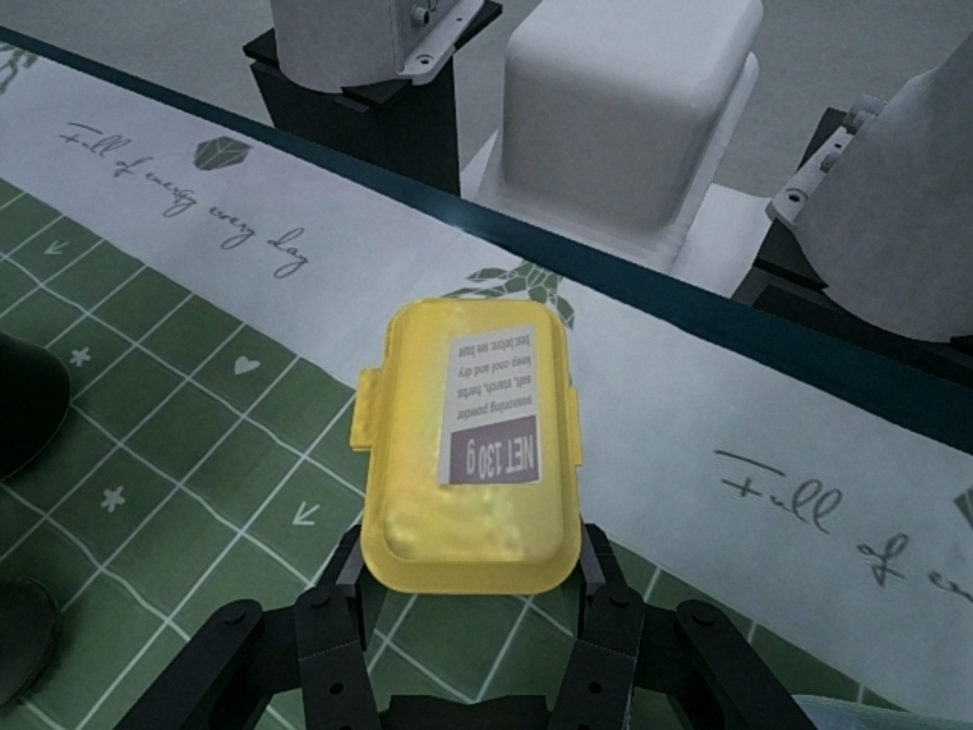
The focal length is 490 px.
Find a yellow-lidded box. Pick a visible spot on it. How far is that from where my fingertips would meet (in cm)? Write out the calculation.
Where the fingertips would meet: pixel (475, 536), depth: about 16.4 cm
Yellow-lidded box: pixel (481, 525), depth: about 12.3 cm
Forward = object depth - fingertip depth = 12.3 - 16.4 = -4.1 cm
Right of the fingertips: about 0.2 cm
Down from the fingertips: about -1.7 cm
Total distance = sqrt(forward^2 + right^2 + down^2) = sqrt((-4.1)^2 + 0.2^2 + (-1.7)^2) = 4.4 cm
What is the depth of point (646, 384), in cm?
30.0
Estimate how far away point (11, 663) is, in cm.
21.5
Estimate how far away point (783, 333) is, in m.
0.319
